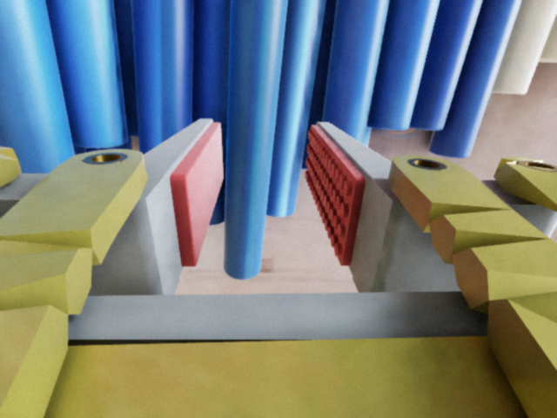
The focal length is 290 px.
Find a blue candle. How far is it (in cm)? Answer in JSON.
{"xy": [253, 104], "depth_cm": 12.6}
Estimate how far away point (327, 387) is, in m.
0.019
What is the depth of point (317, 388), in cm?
1.9
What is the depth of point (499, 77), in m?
0.167
